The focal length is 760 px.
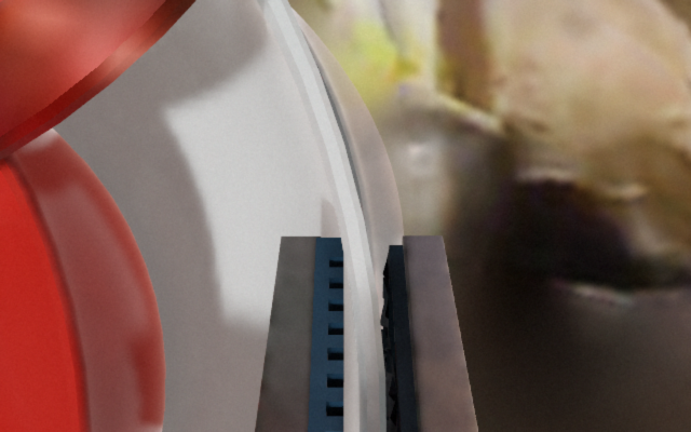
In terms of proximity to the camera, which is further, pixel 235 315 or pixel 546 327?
pixel 546 327

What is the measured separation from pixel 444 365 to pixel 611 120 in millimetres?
136

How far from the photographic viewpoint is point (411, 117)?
23.4cm

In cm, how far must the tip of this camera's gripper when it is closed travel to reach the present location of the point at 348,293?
1.1

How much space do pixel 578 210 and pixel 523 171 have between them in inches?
0.78

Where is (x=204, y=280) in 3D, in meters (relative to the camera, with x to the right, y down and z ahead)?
(-0.032, 0.014, 0.171)

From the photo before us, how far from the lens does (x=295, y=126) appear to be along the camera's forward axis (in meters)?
0.137

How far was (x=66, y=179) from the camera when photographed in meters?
0.131

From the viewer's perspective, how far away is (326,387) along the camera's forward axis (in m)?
0.091

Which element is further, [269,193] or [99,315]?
[269,193]

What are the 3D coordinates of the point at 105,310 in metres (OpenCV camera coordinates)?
(-0.039, 0.015, 0.123)

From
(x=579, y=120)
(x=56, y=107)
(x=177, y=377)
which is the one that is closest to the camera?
(x=56, y=107)

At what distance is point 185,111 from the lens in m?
0.167

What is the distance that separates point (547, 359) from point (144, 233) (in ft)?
0.408

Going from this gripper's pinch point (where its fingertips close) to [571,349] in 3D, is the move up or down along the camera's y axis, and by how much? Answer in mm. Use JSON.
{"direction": "down", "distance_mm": 27}

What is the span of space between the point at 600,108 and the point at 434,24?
5.8 centimetres

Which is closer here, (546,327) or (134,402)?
(134,402)

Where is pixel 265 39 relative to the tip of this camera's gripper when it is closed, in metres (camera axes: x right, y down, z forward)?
(-0.016, -0.042, 0.011)

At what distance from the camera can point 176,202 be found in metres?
0.174

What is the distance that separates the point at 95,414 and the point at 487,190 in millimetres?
148

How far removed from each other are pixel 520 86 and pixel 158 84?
0.108 metres

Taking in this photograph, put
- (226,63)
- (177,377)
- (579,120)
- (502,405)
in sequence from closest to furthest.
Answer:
(226,63)
(177,377)
(579,120)
(502,405)

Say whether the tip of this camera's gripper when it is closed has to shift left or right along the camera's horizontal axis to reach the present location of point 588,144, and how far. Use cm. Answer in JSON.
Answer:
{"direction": "right", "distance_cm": 6.5}

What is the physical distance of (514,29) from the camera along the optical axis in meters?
0.225

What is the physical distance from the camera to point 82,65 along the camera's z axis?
8.2cm

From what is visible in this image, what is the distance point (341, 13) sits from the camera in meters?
0.249

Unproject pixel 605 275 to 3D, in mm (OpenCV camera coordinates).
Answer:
(73, 17, 213)
